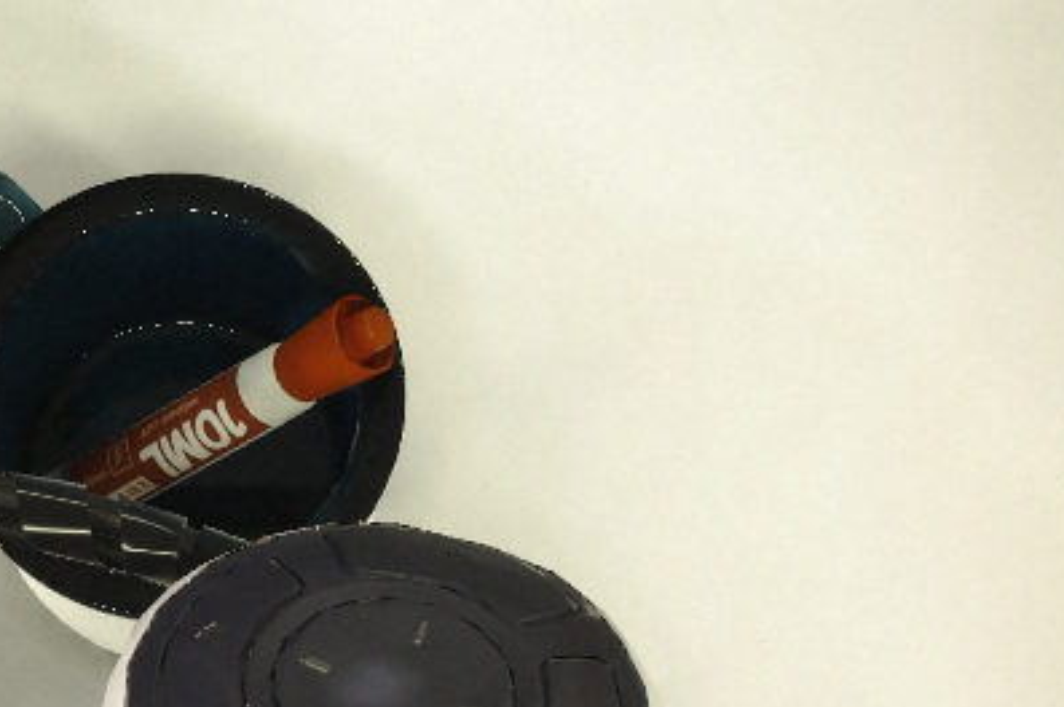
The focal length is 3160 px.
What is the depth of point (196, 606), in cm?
41.2
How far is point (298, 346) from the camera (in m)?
0.701
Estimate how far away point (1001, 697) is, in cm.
79.5
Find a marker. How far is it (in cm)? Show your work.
Position in the image: (247, 386)
Edge pixels: (161, 409), (197, 471)
Span in the image = √((197 − 161)² + (471 − 409)²) = 72 px
Real span ≈ 1.6 cm
Distance = focal length × real span ÷ span in the image = 3160 × 1.6 ÷ 72 = 70.2 cm
